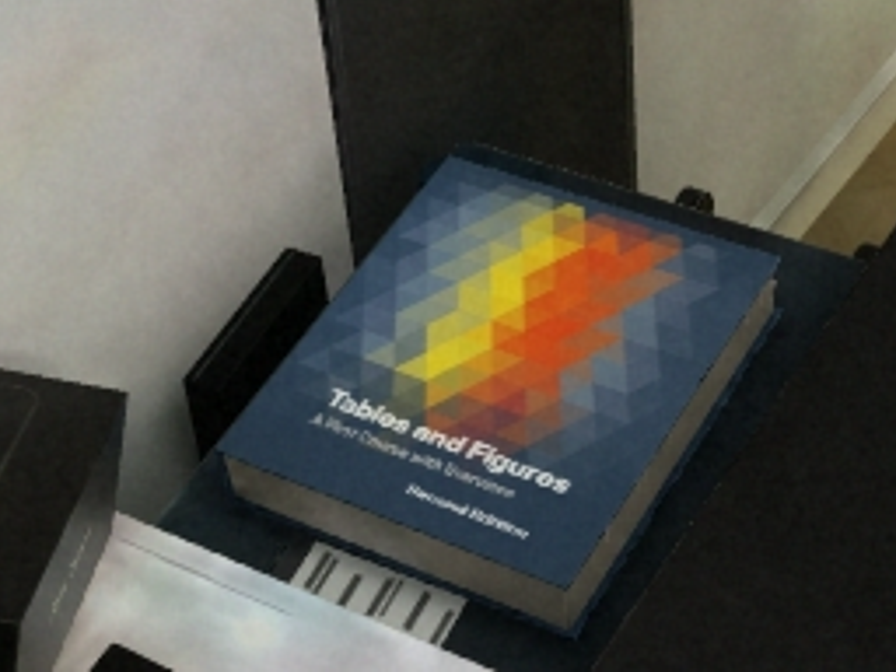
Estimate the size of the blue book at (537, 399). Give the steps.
Real size: about 20.5 cm
Edges: (350, 281), (673, 486)
Apparent size = sqrt((673 - 350)^2 + (486 - 281)^2) = 383 px
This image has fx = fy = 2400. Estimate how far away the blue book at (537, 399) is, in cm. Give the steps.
Depth = focal length * real size / apparent size = 2400 * 20.5 / 383 = 128.5 cm
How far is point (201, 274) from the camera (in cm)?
130.5
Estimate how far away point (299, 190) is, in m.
1.360
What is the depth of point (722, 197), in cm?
188.8
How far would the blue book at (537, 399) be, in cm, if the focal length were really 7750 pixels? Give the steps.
Depth = focal length * real size / apparent size = 7750 * 20.5 / 383 = 414.8 cm
